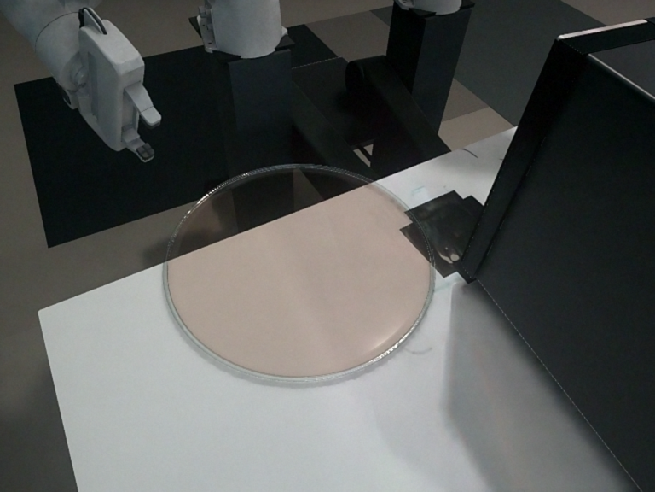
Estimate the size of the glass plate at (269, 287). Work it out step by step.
Real size ~ 36.0 cm
Opposite edges: (163, 272), (435, 272)
Size in pixels = 435 - 163 = 272 px
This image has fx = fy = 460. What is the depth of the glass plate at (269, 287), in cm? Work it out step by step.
Distance = focal length * real size / size in pixels = 460 * 36.0 / 272 = 60.9 cm
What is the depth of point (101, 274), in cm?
151.8
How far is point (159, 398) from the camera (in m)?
0.507
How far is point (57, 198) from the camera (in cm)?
172.0
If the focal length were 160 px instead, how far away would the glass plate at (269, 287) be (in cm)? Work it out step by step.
Distance = focal length * real size / size in pixels = 160 * 36.0 / 272 = 21.2 cm
